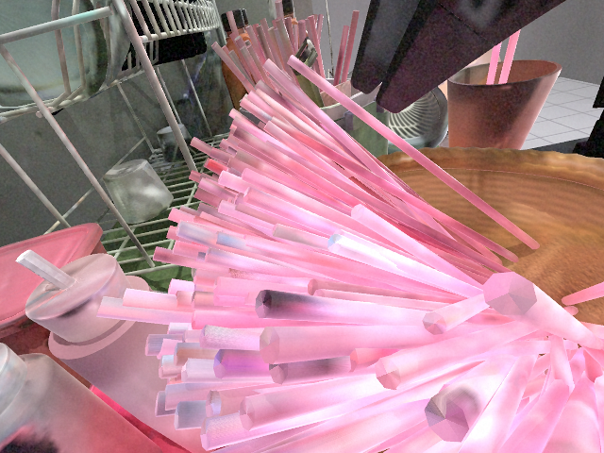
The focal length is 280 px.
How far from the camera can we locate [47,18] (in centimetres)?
20.6

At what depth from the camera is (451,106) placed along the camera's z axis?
0.30 m

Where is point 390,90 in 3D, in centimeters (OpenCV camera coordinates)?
(3.3, -5.2, 10.9)

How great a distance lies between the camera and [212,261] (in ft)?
0.34

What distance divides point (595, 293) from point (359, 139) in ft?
0.65

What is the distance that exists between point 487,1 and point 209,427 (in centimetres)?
14.2

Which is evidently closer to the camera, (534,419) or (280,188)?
(534,419)

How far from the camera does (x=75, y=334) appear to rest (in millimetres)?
116

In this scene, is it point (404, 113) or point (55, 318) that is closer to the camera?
point (55, 318)

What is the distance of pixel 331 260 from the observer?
0.14 m

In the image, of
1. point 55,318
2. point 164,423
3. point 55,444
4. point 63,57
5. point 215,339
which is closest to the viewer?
point 215,339

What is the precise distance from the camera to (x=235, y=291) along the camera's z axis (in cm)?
9.1

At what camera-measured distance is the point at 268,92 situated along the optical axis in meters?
0.19

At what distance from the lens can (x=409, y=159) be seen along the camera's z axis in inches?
9.63

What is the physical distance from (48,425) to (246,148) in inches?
6.68

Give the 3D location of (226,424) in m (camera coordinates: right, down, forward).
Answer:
(-0.018, 0.047, 0.065)
